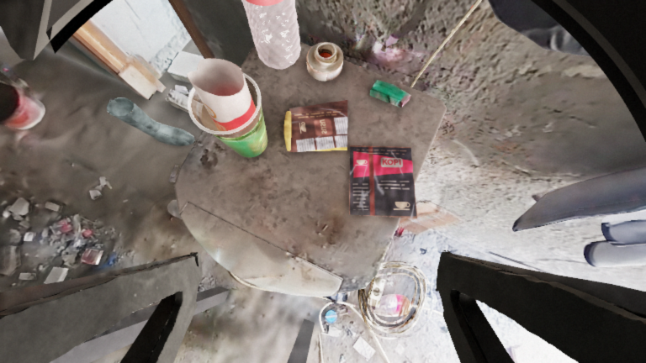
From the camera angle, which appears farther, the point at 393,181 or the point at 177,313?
the point at 393,181

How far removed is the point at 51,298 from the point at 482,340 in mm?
97

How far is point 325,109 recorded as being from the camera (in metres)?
0.384

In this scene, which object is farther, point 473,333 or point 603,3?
point 473,333

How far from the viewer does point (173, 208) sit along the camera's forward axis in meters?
1.404

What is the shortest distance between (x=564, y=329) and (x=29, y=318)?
0.283 feet

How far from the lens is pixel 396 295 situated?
129.7cm

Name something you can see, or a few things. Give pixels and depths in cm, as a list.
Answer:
- tall clear bottle (277, 18): 31.0 cm
- red white container (235, 102): 24.3 cm
- coiled cable (385, 329): 126.3 cm
- red black coffee sachet (383, 186): 35.6 cm
- brown coffee sachet (326, 129): 37.6 cm

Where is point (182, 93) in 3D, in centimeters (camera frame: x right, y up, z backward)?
(-89.0, 55.5, -168.8)

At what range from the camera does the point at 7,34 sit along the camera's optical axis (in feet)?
0.036

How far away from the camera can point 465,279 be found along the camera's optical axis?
7.5 centimetres

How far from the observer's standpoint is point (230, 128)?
0.925ft

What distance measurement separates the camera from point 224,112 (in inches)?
10.01

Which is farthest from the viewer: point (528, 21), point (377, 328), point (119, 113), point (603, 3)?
point (119, 113)

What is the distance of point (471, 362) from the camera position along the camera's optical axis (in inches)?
2.86

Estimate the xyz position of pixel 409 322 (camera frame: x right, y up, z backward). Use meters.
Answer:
(0.409, -0.668, -1.268)

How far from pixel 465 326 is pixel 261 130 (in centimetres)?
28.4
